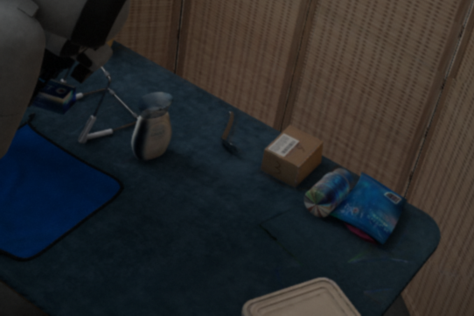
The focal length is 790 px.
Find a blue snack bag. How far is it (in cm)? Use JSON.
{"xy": [372, 207], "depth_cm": 161.7}
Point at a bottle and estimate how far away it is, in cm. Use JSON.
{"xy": [149, 135], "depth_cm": 163.9}
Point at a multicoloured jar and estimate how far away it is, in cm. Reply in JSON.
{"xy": [322, 207], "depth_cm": 160.9}
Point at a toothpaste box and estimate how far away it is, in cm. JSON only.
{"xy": [45, 99], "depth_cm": 153.4}
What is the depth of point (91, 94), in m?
1.839
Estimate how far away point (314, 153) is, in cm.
171.4
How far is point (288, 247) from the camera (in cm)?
155.4
